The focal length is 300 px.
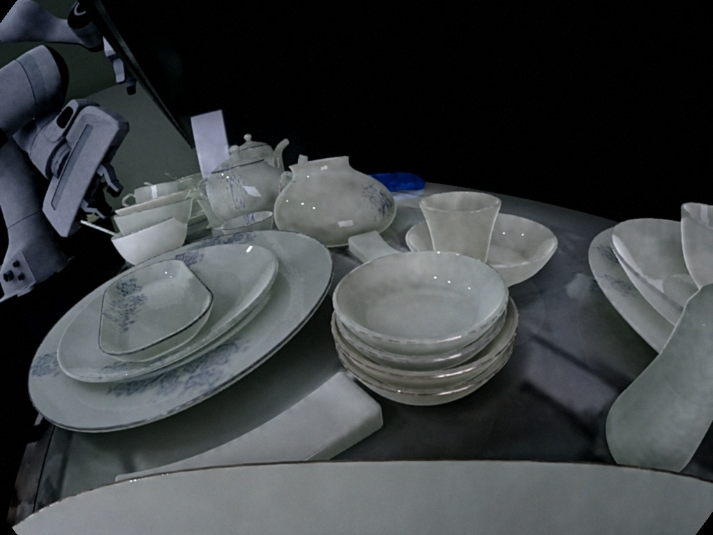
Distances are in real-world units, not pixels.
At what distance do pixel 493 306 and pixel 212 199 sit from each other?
409 millimetres

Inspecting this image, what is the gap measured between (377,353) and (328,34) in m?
0.62

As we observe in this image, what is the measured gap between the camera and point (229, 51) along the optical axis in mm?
437

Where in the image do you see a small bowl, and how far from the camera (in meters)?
(412, 308), 0.131 meters

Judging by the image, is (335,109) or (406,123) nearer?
(406,123)

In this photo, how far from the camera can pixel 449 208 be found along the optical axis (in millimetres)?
224

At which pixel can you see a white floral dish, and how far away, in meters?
[156, 298], 0.206 meters

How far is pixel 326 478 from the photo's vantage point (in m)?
0.06

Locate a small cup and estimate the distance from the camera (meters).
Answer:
(448,217), 0.180 meters

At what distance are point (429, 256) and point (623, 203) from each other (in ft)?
1.08

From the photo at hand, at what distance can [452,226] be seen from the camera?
0.18 m

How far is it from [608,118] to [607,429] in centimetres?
36.5

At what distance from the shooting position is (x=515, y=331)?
0.328 ft

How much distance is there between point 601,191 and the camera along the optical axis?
0.945 ft

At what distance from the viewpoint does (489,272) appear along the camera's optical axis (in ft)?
0.41

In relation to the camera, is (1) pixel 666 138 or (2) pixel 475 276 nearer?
(2) pixel 475 276

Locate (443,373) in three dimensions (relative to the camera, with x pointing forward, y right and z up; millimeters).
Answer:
(89, 28, -34)

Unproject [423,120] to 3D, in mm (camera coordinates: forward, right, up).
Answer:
(548, 138, 302)

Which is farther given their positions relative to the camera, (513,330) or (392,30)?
(392,30)

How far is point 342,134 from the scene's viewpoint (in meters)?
0.88
